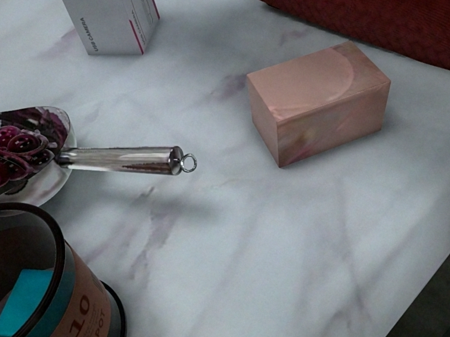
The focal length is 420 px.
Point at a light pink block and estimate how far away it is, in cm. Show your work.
Pixel: (317, 94)
Edges: (253, 124), (386, 76)
Apparent span = √((386 − 253)² + (124 − 76)²) = 141 px
True span ≈ 11.5 cm
Distance from the camera = focal length × true span ÷ apparent span = 420 × 11.5 ÷ 141 = 34.3 cm
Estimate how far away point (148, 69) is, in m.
0.46
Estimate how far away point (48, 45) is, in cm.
50.9
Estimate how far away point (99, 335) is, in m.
0.24
